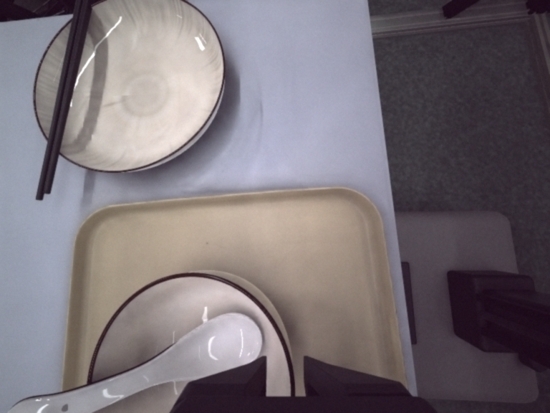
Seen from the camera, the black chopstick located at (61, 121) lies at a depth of 186 mm.
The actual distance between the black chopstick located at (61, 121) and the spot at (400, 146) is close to 929 mm.
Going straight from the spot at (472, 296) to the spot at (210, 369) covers 587 mm.
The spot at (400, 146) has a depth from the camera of 815 mm.
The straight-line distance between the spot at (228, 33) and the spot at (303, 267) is 252 mm.
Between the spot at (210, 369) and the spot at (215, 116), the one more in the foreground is the spot at (210, 369).
